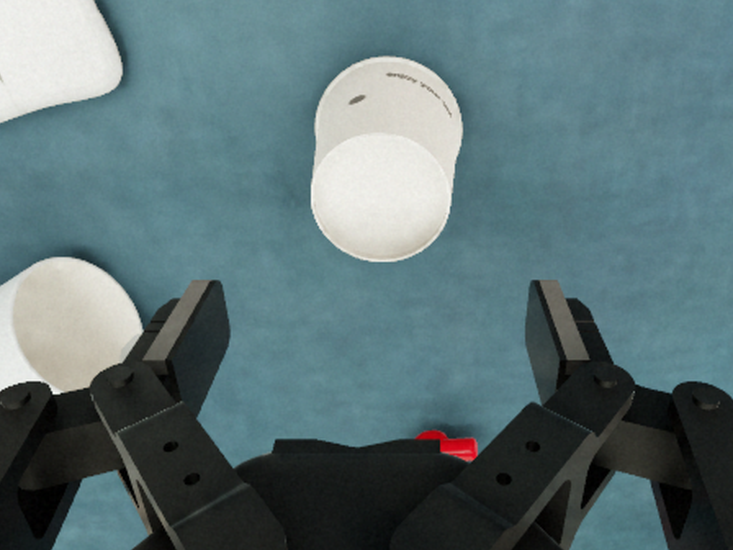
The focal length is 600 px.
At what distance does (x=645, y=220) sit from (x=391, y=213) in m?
0.165

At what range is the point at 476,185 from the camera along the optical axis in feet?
1.030

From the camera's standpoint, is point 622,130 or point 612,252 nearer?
point 622,130

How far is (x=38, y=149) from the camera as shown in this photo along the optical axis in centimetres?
32.2

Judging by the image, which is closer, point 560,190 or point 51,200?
point 560,190

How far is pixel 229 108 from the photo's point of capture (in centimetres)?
30.3

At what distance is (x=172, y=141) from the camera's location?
31.4 centimetres

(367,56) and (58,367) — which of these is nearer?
(367,56)

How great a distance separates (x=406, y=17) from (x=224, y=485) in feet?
0.778

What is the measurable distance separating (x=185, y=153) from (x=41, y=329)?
0.152 meters

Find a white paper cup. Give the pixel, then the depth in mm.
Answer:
(357,203), 234 mm

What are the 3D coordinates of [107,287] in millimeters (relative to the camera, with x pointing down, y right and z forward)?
(6, -148, 359)

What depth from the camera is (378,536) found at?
0.312 ft

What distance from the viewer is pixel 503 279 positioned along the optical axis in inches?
13.47

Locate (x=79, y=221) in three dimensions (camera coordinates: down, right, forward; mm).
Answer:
(-30, -157, 342)

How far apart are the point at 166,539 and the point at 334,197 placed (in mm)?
154

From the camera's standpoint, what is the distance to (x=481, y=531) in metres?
0.085

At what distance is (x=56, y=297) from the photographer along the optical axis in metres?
0.363
